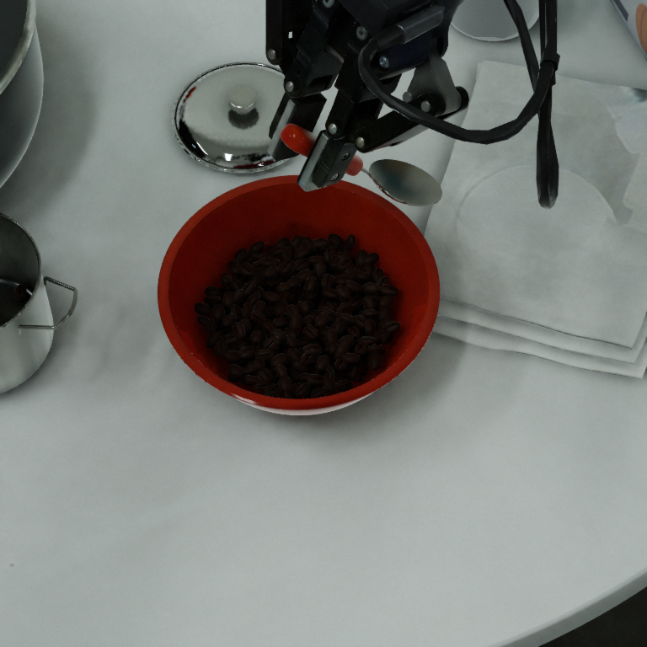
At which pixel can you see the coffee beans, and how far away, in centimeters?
(325,302), 109.8 centimeters

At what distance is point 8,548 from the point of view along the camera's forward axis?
3.389ft

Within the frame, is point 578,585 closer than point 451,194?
Yes

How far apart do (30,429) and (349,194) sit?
0.234m

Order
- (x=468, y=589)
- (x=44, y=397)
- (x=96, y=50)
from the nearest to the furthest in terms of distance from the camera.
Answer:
(x=468, y=589) → (x=44, y=397) → (x=96, y=50)

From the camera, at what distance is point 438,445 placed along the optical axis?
1068 millimetres

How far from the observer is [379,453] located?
1.065 meters

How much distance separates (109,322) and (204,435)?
100 mm

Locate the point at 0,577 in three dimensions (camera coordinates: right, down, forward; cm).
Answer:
(-18.0, 14.1, 102.3)

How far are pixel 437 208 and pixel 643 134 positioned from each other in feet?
0.480

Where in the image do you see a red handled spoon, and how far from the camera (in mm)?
(418,187), 1064 mm

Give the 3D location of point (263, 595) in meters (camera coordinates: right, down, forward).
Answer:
(-0.033, 0.150, 1.016)

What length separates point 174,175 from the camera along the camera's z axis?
3.864 feet

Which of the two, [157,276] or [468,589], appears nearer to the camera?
[468,589]

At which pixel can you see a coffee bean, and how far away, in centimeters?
(273, 389), 105.7 centimeters

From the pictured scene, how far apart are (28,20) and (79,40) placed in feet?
0.487

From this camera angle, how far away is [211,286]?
3.600 feet

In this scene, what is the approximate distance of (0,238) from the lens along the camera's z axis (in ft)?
3.602

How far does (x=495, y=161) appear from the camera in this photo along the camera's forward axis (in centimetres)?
116.8

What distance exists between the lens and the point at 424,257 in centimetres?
107.1
